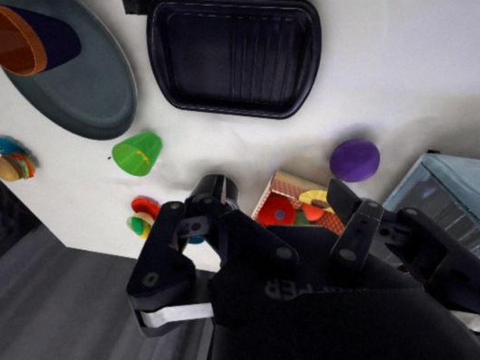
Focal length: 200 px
I need to know which of the dark cup at [58, 48] and the purple oval toy at [351, 168] is closer to the gripper fingertips.
The jaws are nearer to one of the dark cup at [58, 48] and the purple oval toy at [351, 168], namely the purple oval toy.
how do i move the hand so it points straight at the point at [417, 115], left/right and up/down
To aim the arm at the point at [417, 115], jog it 10.3 in to the right and 1.1 in up.
Determine if the end effector, advanced 4.2 in along its pointing direction, would still be short of the green cup at [151, 152].
yep
Is the gripper going to be short of the point at [417, 115] even after moving 10 in in the direction it points?
nope
I need the approach-axis distance from the fingertips to the point at [407, 146].
The remaining forward travel before the fingers are even with the point at [407, 146] is 7.7 in.
Camera view: the green cup at [151, 152] left or right of the gripper?
The green cup at [151, 152] is positioned to the gripper's left.
